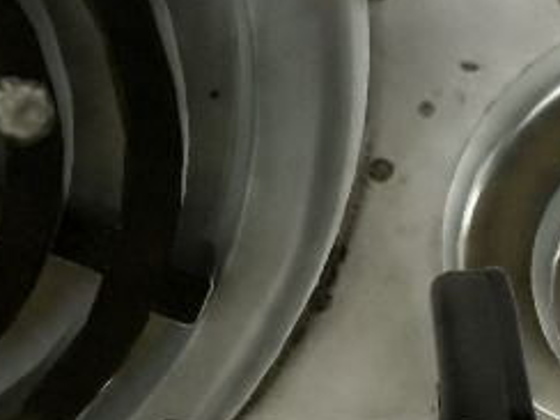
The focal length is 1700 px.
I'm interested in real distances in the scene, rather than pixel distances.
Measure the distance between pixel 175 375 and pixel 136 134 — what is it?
0.030m

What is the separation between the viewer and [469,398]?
0.138 meters

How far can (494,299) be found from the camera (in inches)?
6.14

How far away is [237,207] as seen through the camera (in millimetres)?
171

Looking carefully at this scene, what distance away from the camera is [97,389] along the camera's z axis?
0.172 meters

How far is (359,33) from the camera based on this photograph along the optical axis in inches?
6.66

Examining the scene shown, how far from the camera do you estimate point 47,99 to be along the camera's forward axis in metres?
0.159

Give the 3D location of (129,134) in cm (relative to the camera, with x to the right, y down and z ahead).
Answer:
(-1.4, -0.7, 16.1)

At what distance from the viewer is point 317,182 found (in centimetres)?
17.0

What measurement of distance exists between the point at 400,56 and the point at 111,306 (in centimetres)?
3.9

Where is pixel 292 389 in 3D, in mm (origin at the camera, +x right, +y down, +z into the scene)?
(1, 20, 193)

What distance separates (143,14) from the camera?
15.6 centimetres

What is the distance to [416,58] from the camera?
176 millimetres

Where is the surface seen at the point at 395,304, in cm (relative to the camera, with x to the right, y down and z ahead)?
(1.3, 1.0, 18.8)

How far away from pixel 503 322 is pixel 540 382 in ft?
0.118
